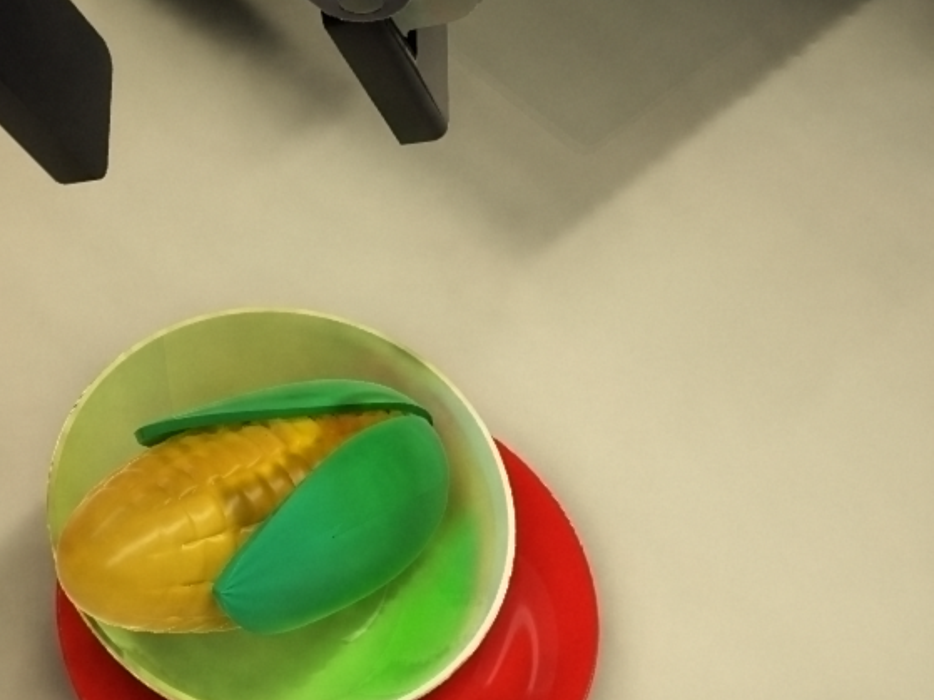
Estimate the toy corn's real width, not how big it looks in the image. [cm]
4.0 centimetres or so.
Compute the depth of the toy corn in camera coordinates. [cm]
The toy corn sits about 34.1 centimetres away.
